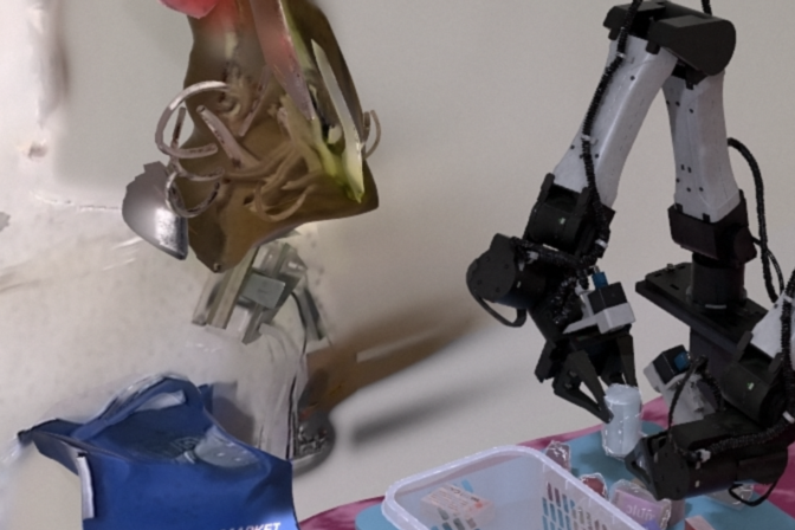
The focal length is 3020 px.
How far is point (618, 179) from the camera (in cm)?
328.0
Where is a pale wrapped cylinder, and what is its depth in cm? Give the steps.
Pixel: (628, 426)
Opposite edges: (618, 455), (625, 384)
Size in pixels = sqrt((625 - 618)^2 + (455 - 384)^2) = 71 px
Physical size: about 7.6 cm
Distance = focal length * physical size / size in pixels = 3020 * 7.6 / 71 = 323.3 cm
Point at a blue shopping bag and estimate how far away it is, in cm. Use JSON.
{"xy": [154, 469], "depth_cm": 355.9}
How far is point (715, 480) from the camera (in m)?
2.980
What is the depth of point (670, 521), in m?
3.365
